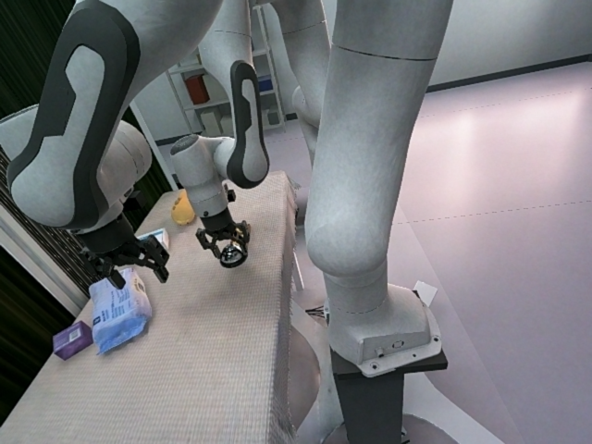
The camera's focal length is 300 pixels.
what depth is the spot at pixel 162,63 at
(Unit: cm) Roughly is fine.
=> 29 centimeters from the camera.
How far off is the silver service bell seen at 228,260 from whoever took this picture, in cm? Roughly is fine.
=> 82 centimeters from the camera.
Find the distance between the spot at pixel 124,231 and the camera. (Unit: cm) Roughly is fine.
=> Its depth is about 50 centimeters.
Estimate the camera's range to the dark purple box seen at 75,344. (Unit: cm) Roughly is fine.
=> I'd say 74 centimeters.
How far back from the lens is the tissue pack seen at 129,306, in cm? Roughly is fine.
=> The camera is 76 centimeters from the tissue pack seen at 129,306.
